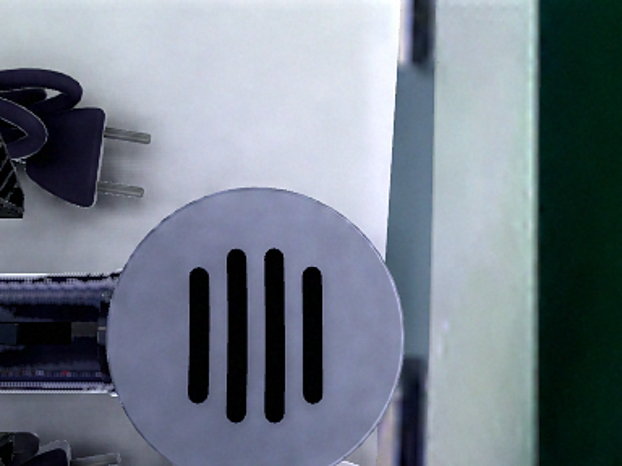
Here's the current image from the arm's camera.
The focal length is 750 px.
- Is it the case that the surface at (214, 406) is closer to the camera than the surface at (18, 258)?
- Yes
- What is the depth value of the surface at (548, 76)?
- Around 326 mm
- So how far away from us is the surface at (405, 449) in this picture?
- Around 287 mm
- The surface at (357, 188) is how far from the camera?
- Around 292 mm
